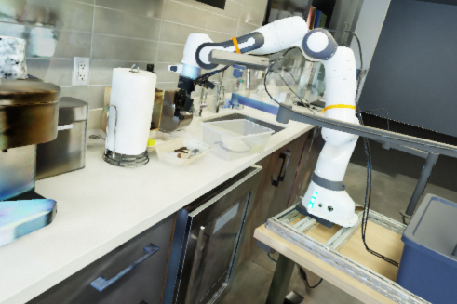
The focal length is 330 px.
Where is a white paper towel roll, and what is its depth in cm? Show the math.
Pixel: (130, 88)
Edge pixels: (124, 154), (135, 68)
Apparent span = √((135 − 124)² + (154 − 68)²) = 87 px
True span ≈ 30.0 cm
Depth = focal length × true span / apparent span = 330 × 30.0 / 87 = 113.8 cm
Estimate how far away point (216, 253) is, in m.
1.399
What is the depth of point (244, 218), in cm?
158.4
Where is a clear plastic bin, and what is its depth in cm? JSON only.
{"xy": [250, 138], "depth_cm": 147.6}
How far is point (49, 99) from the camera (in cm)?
69.5
